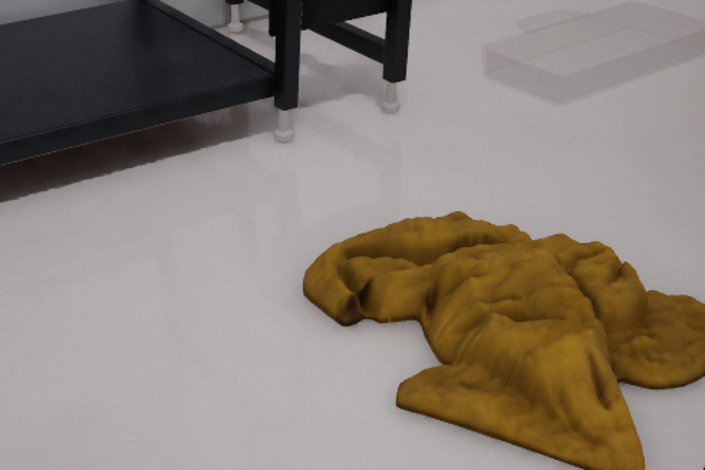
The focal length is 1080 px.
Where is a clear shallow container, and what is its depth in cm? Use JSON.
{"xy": [593, 51], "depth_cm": 67.6}
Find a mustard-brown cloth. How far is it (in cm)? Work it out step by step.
Position in the image: (488, 331)
Endpoints: (311, 263), (684, 386)
Size in the image = sqrt((684 - 311)**2 + (386 - 263)**2) = 393 px
Real size ~ 14.8 cm
Depth = focal length * real size / size in the image = 1080 * 14.8 / 393 = 40.7 cm
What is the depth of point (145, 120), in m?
0.525
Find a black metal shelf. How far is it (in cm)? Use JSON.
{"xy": [122, 85], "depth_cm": 54.6}
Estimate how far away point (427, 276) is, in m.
0.424
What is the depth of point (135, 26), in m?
0.623
